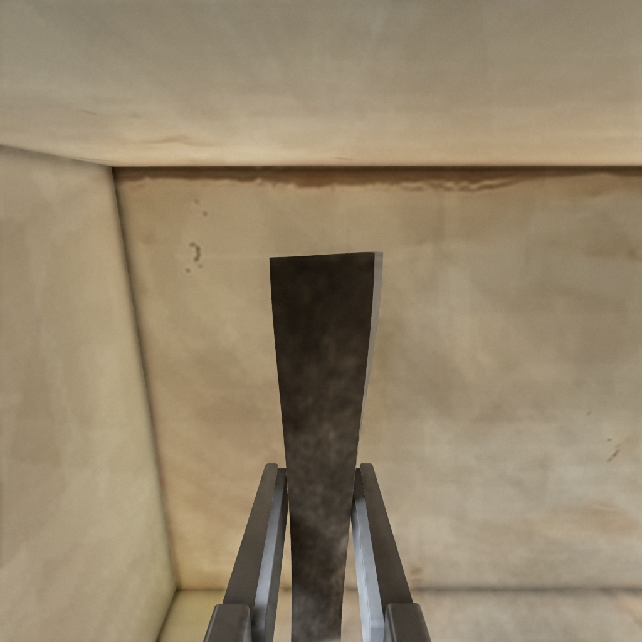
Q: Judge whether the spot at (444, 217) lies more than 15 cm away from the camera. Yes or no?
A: Yes
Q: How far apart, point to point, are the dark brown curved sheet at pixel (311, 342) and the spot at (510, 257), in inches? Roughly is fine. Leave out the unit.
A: 7
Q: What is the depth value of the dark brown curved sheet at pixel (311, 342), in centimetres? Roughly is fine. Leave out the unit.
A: 9
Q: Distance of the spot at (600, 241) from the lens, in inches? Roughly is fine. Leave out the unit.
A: 8
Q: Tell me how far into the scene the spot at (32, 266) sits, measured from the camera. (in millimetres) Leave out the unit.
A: 146
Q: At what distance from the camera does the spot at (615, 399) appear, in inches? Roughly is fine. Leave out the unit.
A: 10
